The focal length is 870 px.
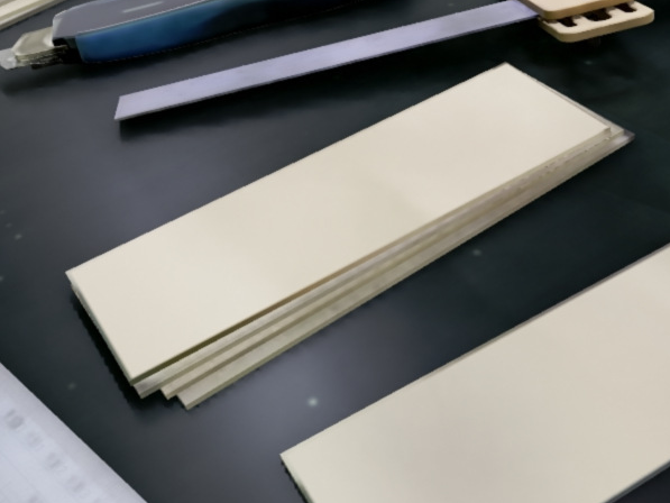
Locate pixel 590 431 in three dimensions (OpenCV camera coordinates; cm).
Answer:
(5.9, 4.2, 20.2)

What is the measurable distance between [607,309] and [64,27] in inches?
9.39

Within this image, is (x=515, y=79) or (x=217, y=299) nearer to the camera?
(x=217, y=299)

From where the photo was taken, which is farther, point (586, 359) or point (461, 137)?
point (461, 137)

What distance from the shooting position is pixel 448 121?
0.939 feet

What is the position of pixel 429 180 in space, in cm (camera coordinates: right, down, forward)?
(2.9, -2.2, 26.6)

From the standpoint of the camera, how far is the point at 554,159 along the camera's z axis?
0.267 meters

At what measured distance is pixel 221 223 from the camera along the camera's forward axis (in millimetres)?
263

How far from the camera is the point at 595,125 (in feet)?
0.903

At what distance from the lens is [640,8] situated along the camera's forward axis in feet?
0.990

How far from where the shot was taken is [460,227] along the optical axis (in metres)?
0.257

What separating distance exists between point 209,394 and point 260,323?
0.92 inches

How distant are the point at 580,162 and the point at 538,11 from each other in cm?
7.2

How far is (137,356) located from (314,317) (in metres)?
0.048

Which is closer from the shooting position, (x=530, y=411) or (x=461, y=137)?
(x=530, y=411)

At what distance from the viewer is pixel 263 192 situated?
271 millimetres

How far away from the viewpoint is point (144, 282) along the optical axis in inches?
9.78

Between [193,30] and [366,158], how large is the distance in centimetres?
11.7

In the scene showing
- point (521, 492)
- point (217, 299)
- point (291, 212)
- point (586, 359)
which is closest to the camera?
point (521, 492)

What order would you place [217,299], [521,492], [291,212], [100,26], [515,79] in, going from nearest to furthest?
[521,492] → [217,299] → [291,212] → [515,79] → [100,26]

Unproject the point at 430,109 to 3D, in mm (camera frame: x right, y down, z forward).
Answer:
(32, -48, 292)

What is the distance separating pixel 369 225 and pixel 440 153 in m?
0.039

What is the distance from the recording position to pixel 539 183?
10.55 inches
